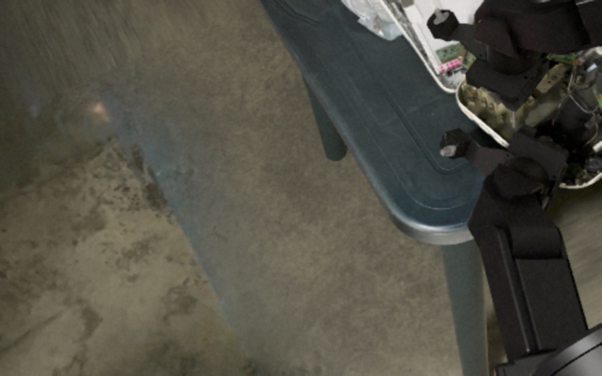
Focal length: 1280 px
Question: If I'm looking through this camera, how far away is the surface at (x=530, y=279)? Answer in meters.
Answer: About 1.29 m.

Question: Could you estimate how far the surface at (x=582, y=159) is from the camera? Answer in meters.
Answer: 1.52 m or so.

Question: How do the surface at (x=569, y=306) and the surface at (x=448, y=276) compare, which is closer to the camera?
Answer: The surface at (x=569, y=306) sits closer.

Question: Which one is farther, camera-wise: the surface at (x=523, y=243) or the surface at (x=564, y=142)?
Answer: the surface at (x=564, y=142)

Question: depth from camera for the surface at (x=456, y=9)
Answer in meters.
Answer: The surface at (x=456, y=9) sits about 1.64 m away.

Question: What distance is there between the surface at (x=564, y=142) and the surface at (x=530, y=279)? Answer in meters.
Answer: About 0.30 m.

